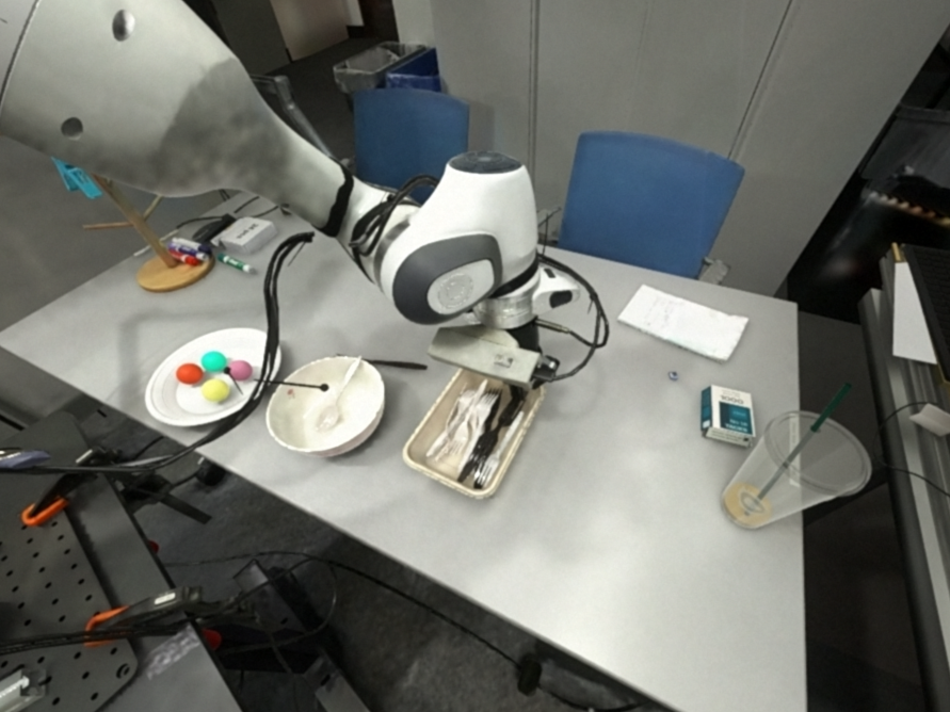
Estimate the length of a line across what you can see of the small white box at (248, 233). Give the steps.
Physical size: about 12.1 cm
Opposite edges: (228, 249), (266, 220)
Size in the image = sqrt((266 - 228)^2 + (249 - 220)^2) = 48 px
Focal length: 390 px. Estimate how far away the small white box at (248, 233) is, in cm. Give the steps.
Distance = focal length * physical size / size in the image = 390 * 12.1 / 48 = 98.3 cm
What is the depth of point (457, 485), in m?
0.537
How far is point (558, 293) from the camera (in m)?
0.458
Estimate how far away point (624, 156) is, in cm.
104.7
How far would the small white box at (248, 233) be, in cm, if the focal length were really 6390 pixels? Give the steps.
Distance = focal length * physical size / size in the image = 6390 * 12.1 / 48 = 1610.8 cm
